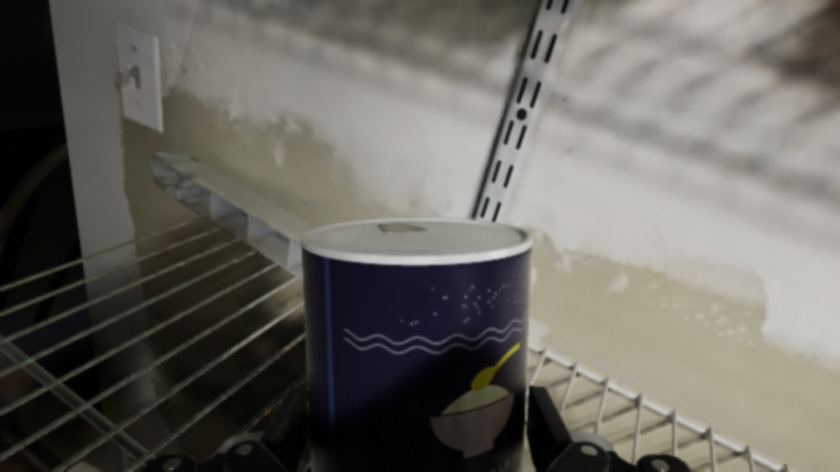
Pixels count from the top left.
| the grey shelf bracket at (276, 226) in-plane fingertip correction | Left 11.9 cm and up 3.4 cm |
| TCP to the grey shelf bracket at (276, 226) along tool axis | 21.7 cm |
